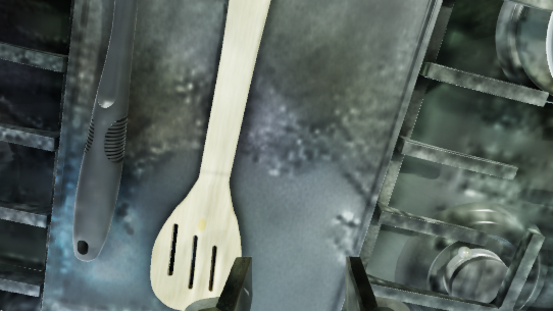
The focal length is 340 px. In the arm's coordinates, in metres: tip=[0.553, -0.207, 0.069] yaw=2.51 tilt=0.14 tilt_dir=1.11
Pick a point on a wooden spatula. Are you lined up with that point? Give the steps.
Wooden spatula: at (204, 205)
Spot straight below the gripper: (296, 183)
Offset right in the image ~ -0.066 m
Offset up in the image ~ -0.013 m
Image right, in the arm's axes = (cos(yaw), sin(yaw)) = (cos(2.51), sin(2.51)) = (-0.807, 0.590)
Image up, in the arm's axes = (-sin(yaw), cos(yaw)) = (-0.590, -0.807)
Move = offset right * image right + offset up * image up = -0.066 * (-0.807, 0.590) + (-0.013) * (-0.590, -0.807) = (0.061, -0.028) m
Target = tip + move = (0.553, -0.207) + (0.061, -0.028) = (0.614, -0.235) m
Length of the move = sqrt(0.061**2 + (-0.028)**2) = 0.067 m
Lined up (within 0.02 m)? 0.067 >= 0.02, so no
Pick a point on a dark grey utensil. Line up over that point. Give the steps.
Dark grey utensil: at (101, 190)
Spot straight below the gripper: (296, 183)
Offset right in the image ~ -0.129 m
Offset up in the image ~ 0.006 m (measured parallel to the ground, though from here the point appears below the landing spot)
Image right, in the arm's axes = (cos(yaw), sin(yaw)) = (cos(2.51), sin(2.51)) = (-0.807, 0.590)
Image up, in the arm's axes = (-sin(yaw), cos(yaw)) = (-0.590, -0.807)
Move = offset right * image right + offset up * image up = -0.129 * (-0.807, 0.590) + 0.006 * (-0.590, -0.807) = (0.101, -0.081) m
Target = tip + move = (0.553, -0.207) + (0.101, -0.081) = (0.654, -0.288) m
Length of the move = sqrt(0.101**2 + (-0.081)**2) = 0.129 m
Lined up already (within 0.02 m)? 0.129 >= 0.02, so no
